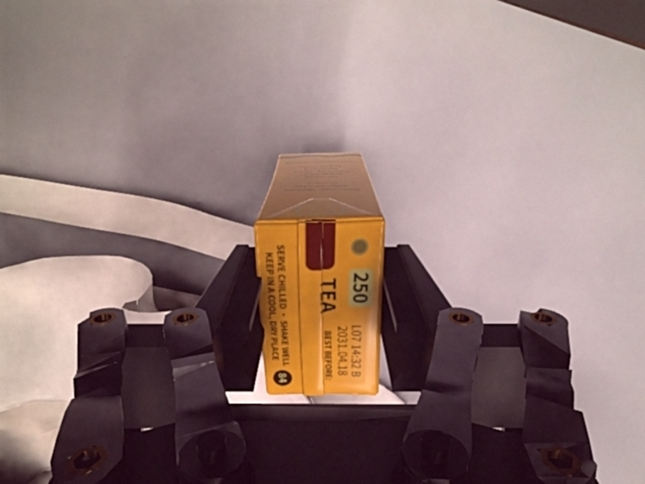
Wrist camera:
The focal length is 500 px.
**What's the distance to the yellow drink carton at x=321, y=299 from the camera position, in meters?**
0.156 meters.

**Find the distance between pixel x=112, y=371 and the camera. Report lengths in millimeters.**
101 millimeters.

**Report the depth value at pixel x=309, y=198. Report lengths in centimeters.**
16.9 centimeters.

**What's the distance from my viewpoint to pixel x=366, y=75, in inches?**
10.0 inches.

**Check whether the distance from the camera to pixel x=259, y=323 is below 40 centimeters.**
Yes.

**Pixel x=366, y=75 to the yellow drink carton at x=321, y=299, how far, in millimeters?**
145 millimeters.

